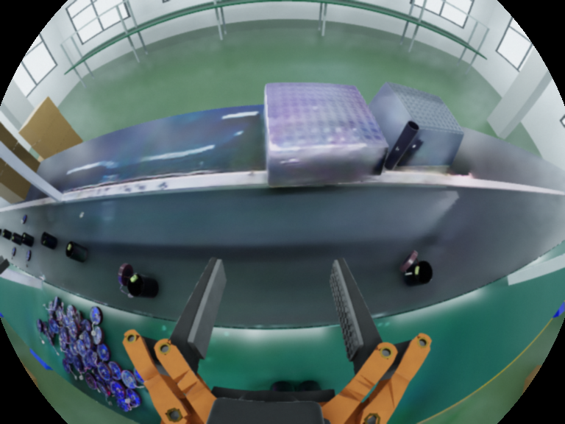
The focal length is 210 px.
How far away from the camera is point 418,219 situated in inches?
21.75

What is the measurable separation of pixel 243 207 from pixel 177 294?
302 mm

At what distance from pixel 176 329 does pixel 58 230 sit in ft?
3.499

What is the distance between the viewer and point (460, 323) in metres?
0.400

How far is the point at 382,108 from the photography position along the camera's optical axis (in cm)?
66.6

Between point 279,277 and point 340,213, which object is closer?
point 279,277

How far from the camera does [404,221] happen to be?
0.550 metres

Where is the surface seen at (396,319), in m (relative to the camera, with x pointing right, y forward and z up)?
(0.295, 0.431, -0.276)

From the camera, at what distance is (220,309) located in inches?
18.13

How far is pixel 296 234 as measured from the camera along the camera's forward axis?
1.775 ft

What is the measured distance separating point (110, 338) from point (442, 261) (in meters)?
1.042

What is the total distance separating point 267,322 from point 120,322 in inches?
17.51

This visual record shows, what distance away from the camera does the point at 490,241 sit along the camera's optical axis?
1.670ft

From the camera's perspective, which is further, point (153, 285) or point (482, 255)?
point (482, 255)

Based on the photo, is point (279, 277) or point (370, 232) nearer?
point (279, 277)

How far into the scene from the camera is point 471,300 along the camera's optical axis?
424 millimetres

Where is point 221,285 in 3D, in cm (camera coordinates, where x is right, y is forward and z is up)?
(-4.0, 12.5, -4.8)
